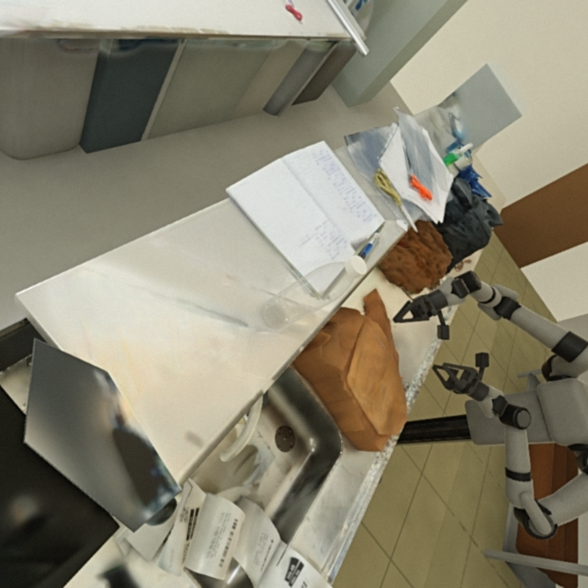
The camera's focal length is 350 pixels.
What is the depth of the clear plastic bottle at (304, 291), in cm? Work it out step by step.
True span ≈ 5.9 cm
Edges: (298, 279), (316, 311)
Span in pixels = √((316 − 298)² + (311 − 279)²) = 37 px
Depth = focal length × true span / span in pixels = 350 × 5.9 / 37 = 55.8 cm
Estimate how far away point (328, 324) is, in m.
0.922
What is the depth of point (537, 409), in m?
1.211
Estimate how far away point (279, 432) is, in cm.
95.1
